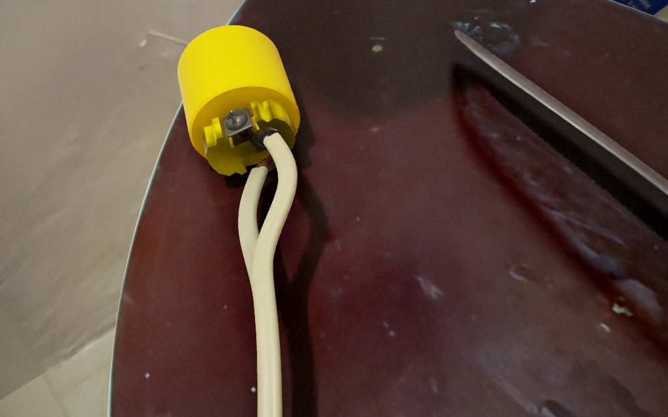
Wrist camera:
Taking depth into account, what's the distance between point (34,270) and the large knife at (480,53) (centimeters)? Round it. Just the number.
61
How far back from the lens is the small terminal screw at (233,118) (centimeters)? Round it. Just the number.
18
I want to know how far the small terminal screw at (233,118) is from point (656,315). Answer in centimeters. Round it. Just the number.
12
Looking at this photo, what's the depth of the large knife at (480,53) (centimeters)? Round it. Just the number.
21
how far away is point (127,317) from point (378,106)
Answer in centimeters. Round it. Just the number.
10
